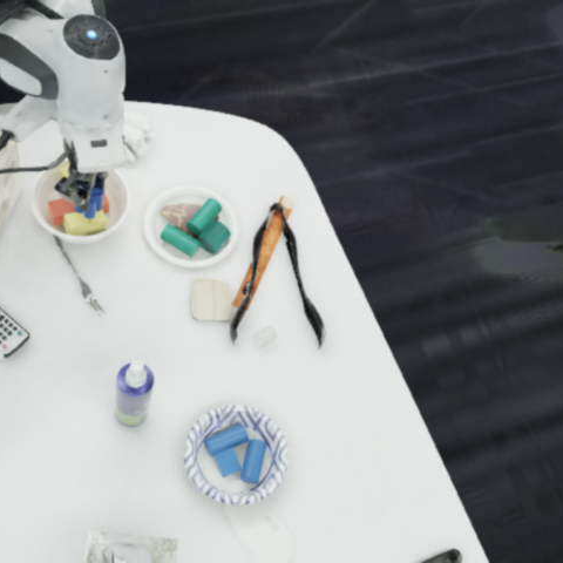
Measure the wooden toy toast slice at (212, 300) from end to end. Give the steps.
True span ≈ 6.4 cm
Endpoints: (190, 300), (230, 300)
Span in pixels = 230 - 190 = 40 px
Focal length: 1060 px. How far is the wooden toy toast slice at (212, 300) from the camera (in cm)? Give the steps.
Depth = focal length × true span / span in pixels = 1060 × 6.4 / 40 = 169.6 cm
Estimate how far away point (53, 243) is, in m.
1.675
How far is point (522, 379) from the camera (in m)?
2.616
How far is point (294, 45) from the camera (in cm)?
291.5
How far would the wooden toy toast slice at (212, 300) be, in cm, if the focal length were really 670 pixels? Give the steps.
Depth = focal length × true span / span in pixels = 670 × 6.4 / 40 = 107.2 cm
